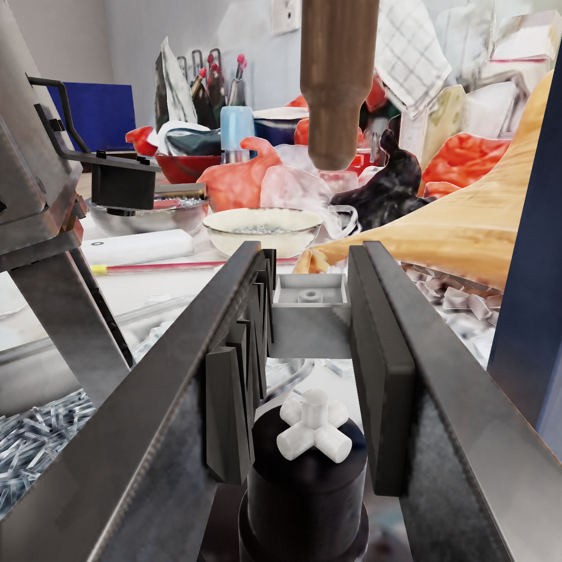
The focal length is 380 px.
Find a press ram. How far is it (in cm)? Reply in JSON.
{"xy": [327, 34], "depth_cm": 6.5}
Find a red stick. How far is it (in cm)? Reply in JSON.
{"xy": [95, 269], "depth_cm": 46.2}
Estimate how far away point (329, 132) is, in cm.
7.2
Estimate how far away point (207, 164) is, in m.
1.05
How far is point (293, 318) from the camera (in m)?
0.08
